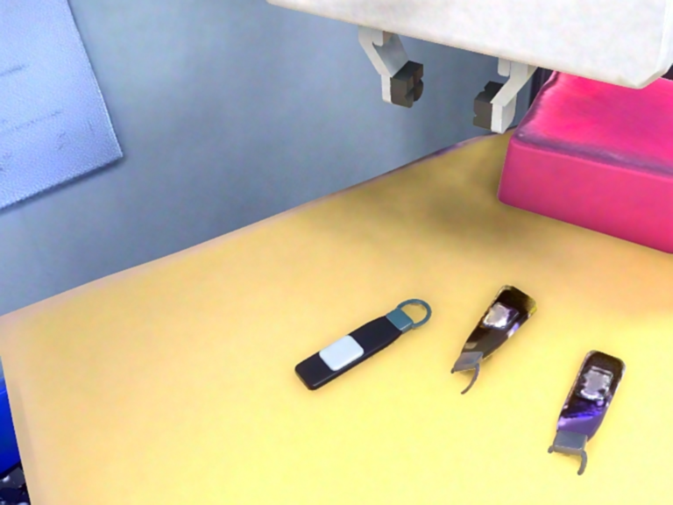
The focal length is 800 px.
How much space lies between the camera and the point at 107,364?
0.466 meters

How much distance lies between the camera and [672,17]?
0.973 feet

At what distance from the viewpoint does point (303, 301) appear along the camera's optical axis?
49.0 cm

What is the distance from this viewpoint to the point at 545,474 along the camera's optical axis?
0.394 m

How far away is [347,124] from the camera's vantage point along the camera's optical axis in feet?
3.360

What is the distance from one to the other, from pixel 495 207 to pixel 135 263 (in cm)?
54.5

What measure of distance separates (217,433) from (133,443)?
0.045 meters

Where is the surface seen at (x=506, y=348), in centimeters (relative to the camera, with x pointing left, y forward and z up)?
(-9.6, 45.1, -5.4)

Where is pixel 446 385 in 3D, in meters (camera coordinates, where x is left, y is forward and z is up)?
(-0.060, 0.437, -0.072)

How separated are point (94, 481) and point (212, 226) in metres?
0.600

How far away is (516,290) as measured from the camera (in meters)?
0.472

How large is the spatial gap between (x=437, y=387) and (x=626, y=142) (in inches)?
7.55

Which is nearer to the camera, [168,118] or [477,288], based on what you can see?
[477,288]

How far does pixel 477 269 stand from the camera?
0.497m

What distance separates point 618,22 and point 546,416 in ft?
0.677

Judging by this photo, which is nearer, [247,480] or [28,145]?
[247,480]

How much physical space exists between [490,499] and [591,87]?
0.289 m

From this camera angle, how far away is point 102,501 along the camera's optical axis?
1.320ft

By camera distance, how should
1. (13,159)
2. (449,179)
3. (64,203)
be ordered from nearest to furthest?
(449,179), (13,159), (64,203)

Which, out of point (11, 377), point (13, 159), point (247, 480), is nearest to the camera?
point (247, 480)

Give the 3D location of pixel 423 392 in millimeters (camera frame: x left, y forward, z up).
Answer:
(-47, 435, -76)

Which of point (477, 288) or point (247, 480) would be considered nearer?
point (247, 480)

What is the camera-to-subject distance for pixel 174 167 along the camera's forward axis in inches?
35.75
